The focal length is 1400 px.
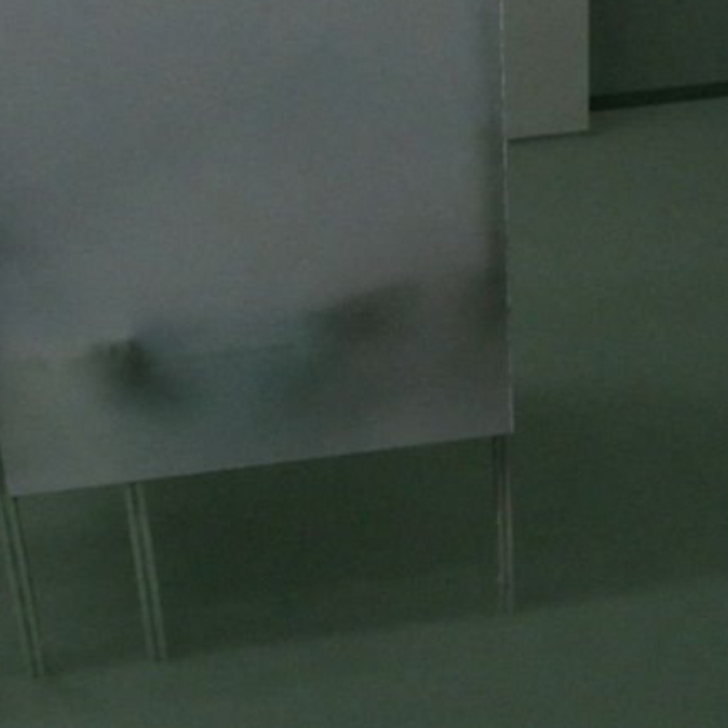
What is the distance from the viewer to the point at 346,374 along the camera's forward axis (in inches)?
111.49

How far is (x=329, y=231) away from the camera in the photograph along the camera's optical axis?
270.1 centimetres

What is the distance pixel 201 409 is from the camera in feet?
9.231

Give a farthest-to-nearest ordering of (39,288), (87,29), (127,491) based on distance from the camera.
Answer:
(127,491)
(39,288)
(87,29)

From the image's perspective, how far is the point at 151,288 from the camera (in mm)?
2692

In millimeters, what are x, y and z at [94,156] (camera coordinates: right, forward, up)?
(-499, 2570, 384)

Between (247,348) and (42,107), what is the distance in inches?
24.24

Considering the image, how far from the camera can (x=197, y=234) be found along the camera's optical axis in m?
2.663

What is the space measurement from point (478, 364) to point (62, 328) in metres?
0.838

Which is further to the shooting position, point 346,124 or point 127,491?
point 127,491

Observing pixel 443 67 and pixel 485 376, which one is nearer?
pixel 443 67

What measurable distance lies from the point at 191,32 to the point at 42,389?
76.2 cm

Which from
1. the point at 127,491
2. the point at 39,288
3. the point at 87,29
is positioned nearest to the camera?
the point at 87,29

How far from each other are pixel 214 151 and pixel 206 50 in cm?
18.8

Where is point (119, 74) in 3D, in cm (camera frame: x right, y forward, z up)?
(-44.4, 251.6, 52.5)

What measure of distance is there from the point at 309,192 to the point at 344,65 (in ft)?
0.822

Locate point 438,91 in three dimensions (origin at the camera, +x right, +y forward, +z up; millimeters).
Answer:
(140, 2622, 512)

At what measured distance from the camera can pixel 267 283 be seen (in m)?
2.725

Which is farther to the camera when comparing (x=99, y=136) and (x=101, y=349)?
(x=101, y=349)

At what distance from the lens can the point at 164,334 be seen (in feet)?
8.975

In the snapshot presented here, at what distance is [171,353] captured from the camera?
2.754m

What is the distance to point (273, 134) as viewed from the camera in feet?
8.550

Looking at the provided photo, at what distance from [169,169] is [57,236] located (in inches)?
9.75
